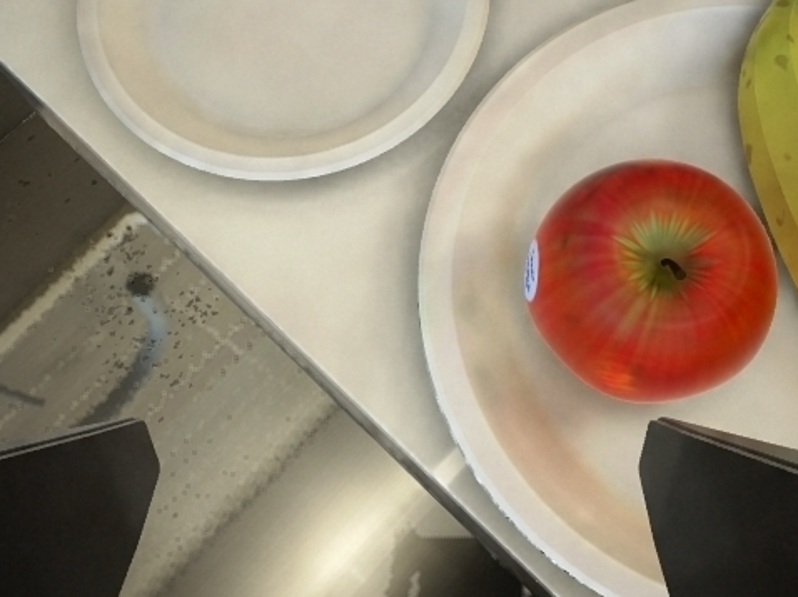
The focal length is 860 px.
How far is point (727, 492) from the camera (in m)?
0.095
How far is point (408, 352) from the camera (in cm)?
29.7
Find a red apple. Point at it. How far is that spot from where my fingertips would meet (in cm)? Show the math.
Where the fingertips would meet: at (398, 441), depth ≈ 13.0 cm
Red apple: at (665, 255), depth ≈ 24.0 cm
Ahead = object depth - fingertip depth = 24.0 - 13.0 = 11.0 cm
Right of the fingertips ≈ 6.9 cm
Down from the fingertips ≈ -3.9 cm
Total distance = √(ahead² + right² + down²) = √(11.0² + 6.9² + (-3.9)²) = 13.6 cm
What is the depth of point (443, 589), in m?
0.440
